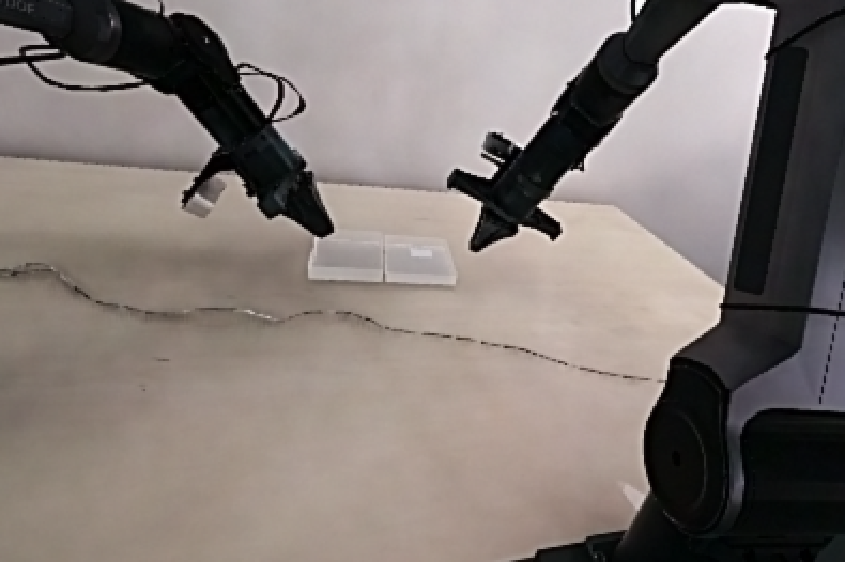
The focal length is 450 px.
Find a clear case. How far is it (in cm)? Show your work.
Pixel: (409, 266)
Edge pixels: (310, 253), (453, 260)
Size in the image = sqrt((453 - 310)**2 + (260 - 253)**2) = 143 px
True size ~ 19.3 cm
Depth = focal length * true size / size in the image = 450 * 19.3 / 143 = 60.7 cm
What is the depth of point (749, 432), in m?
0.19
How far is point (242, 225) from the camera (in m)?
0.64
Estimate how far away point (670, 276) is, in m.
0.75
